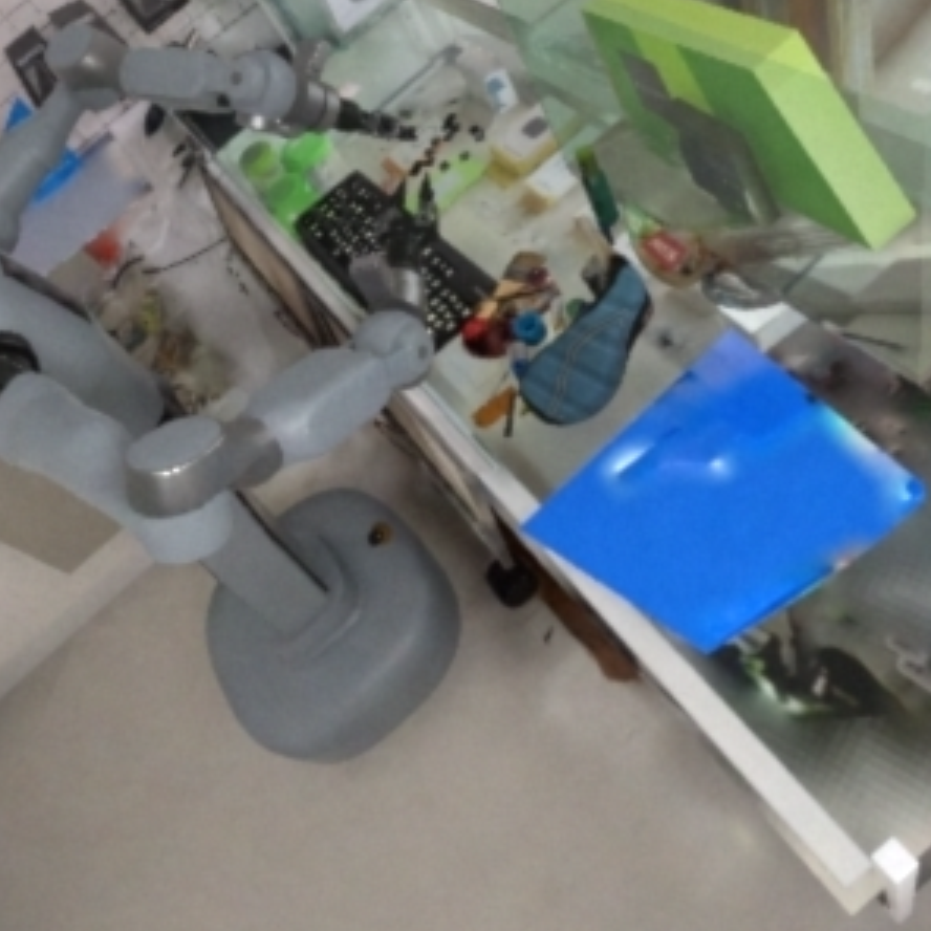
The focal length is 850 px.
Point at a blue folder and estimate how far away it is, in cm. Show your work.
Location: (658, 507)
Endpoints: (628, 600), (833, 409)
Size in pixels = sqrt((833 - 628)^2 + (600 - 409)^2) = 280 px
True size ≈ 29.9 cm
Distance = focal length * true size / size in pixels = 850 * 29.9 / 280 = 90.8 cm
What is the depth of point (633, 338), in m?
1.050
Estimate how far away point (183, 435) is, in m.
0.808
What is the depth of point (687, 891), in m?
1.547
